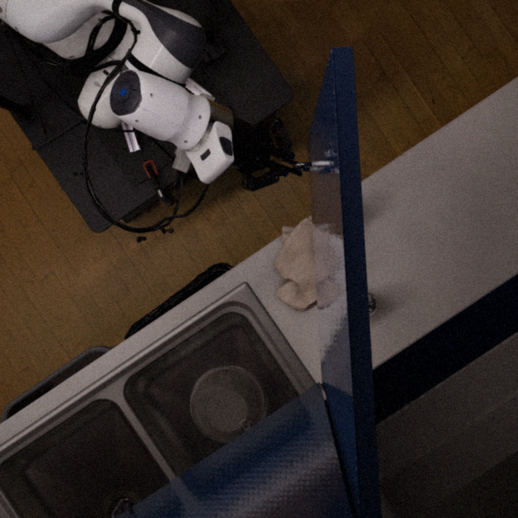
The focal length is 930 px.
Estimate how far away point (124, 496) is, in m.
2.416
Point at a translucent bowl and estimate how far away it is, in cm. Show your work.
Position in the image: (241, 408)
Opposite edges: (194, 422), (258, 379)
Size in the image = √((258 - 194)² + (422 - 379)²) = 77 px
Actual size ≈ 19.4 cm
Distance from the camera = focal length × actual size / size in the image = 930 × 19.4 / 77 = 234.3 cm
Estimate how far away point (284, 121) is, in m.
3.083
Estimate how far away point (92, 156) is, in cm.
227.3
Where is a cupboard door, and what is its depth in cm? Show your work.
Position in the image: (334, 288)
Opposite edges: (321, 86), (344, 467)
Size in the image = √((344 - 321)² + (467 - 86)²) = 382 px
Actual size ≈ 42.8 cm
Distance from the camera = focal length × actual size / size in the image = 930 × 42.8 / 382 = 104.2 cm
